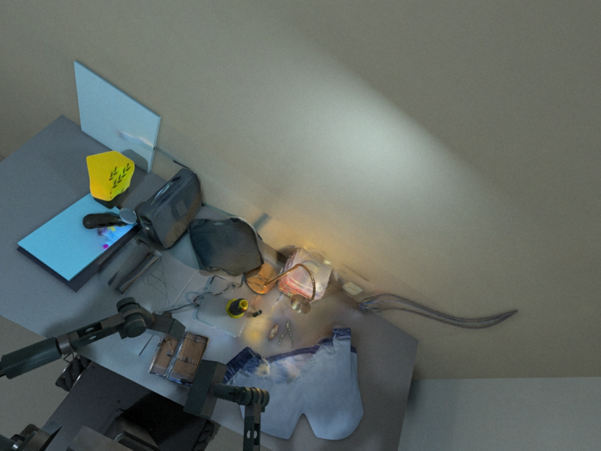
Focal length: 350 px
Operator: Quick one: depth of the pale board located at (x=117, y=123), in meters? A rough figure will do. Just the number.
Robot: 1.2
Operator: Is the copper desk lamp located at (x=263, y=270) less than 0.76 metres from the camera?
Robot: No.
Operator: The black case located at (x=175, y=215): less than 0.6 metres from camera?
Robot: No.
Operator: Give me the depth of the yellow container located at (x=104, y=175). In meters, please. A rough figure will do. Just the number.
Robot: 1.1
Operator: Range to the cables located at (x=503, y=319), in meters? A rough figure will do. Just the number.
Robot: 1.2
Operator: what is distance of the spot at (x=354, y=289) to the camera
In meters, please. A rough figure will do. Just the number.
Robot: 1.5
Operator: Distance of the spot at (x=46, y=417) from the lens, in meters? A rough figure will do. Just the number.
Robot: 1.5
